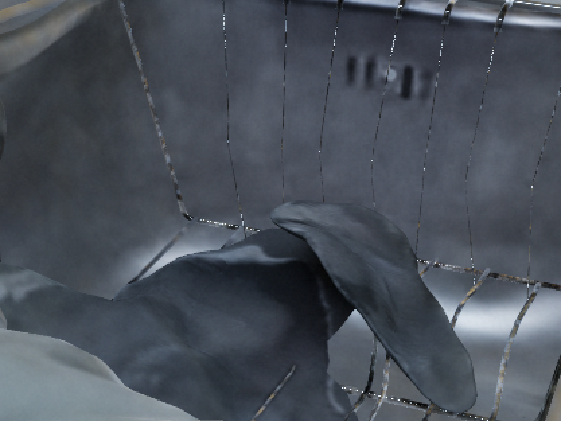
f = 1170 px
Question: The point at (x=440, y=147) is how far from the camera?
Answer: I'd estimate 0.609 m.

Question: Is the point at (x=410, y=210) less than 0.38 m out from the lens?
Answer: No.

Question: The point at (x=288, y=198): how much farther than the point at (x=70, y=26)?
Answer: 0.089 m, approximately.

